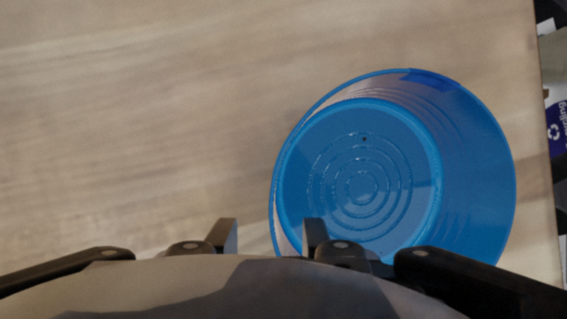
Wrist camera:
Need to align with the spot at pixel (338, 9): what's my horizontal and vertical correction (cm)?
Correction is 3.2 cm right and 9.3 cm up.
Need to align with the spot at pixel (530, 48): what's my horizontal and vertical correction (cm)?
Correction is 14.2 cm right and 7.6 cm up.
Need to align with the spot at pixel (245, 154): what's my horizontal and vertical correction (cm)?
Correction is 1.5 cm left and 2.0 cm up.
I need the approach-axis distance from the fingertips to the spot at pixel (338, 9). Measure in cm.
The spot at pixel (338, 9): 10.8 cm.
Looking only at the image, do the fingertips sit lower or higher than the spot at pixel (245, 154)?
In the image, the fingertips appear lower than the spot at pixel (245, 154).
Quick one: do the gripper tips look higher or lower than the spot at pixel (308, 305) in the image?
In the image, the gripper tips appear higher than the spot at pixel (308, 305).
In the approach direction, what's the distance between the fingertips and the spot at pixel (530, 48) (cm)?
13.6 cm ahead.
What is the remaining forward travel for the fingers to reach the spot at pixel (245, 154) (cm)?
Close to 9.7 cm.
